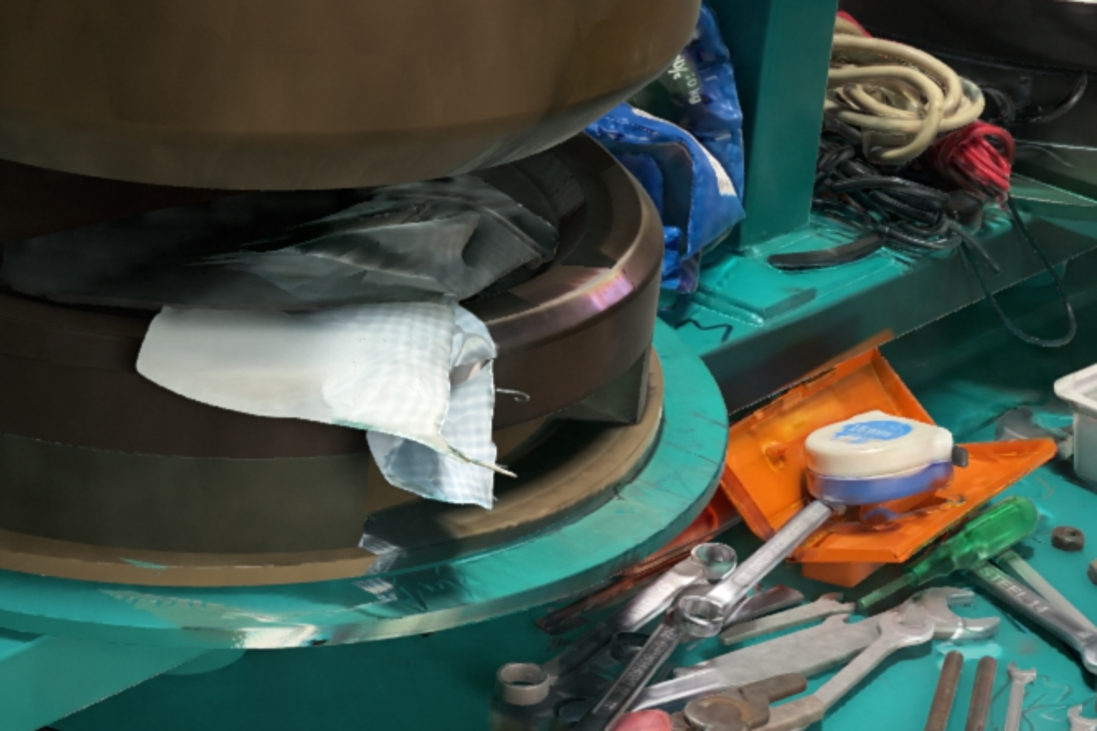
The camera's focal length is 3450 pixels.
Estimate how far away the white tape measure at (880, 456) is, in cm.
166.1
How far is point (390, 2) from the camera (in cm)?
123.6
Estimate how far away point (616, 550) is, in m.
1.380
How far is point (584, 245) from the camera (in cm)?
143.0
